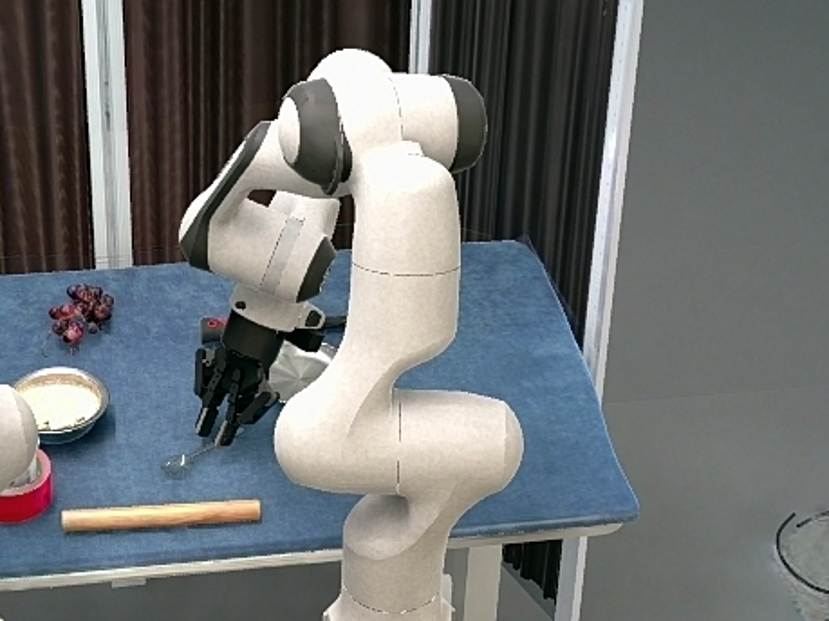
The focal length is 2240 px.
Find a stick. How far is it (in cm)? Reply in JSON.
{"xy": [85, 519], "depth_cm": 268.0}
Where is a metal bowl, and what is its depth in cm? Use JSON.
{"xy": [62, 378], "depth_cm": 288.0}
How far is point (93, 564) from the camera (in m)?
2.655
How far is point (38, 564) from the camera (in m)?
2.647
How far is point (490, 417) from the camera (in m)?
2.285
